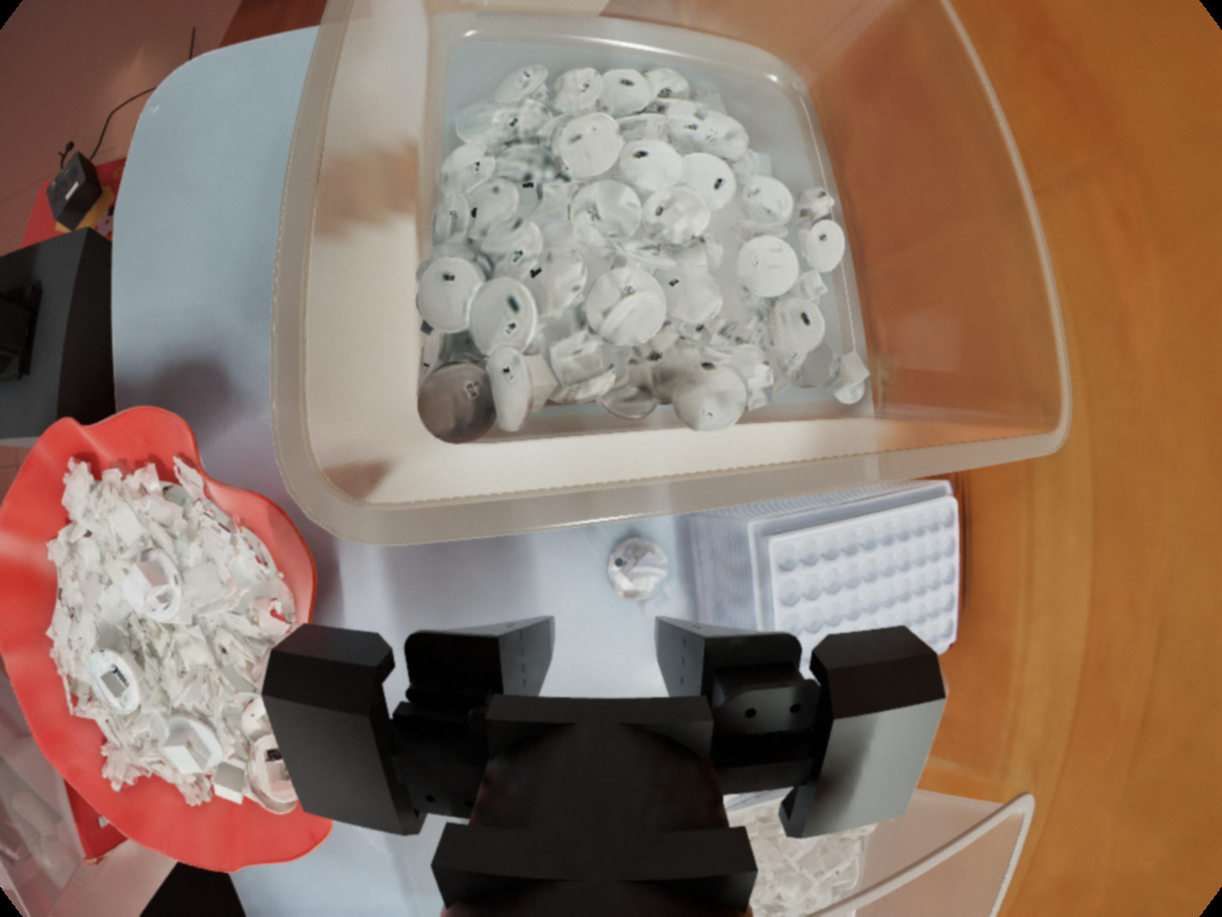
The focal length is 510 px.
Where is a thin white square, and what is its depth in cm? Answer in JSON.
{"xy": [213, 588], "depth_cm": 17.3}
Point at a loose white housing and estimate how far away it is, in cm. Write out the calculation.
Pixel: (645, 555)
Endpoints: (637, 538), (637, 600)
Span in pixels = 600 - 538 = 62 px
Real span: about 3.3 cm
Depth = focal length * real span / span in pixels = 510 * 3.3 / 62 = 27.1 cm
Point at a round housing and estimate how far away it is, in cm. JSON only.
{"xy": [191, 739], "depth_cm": 15.3}
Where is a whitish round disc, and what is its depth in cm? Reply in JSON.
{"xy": [606, 207], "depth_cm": 21.6}
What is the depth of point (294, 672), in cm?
10.6
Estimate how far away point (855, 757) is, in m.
0.103
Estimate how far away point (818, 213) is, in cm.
27.1
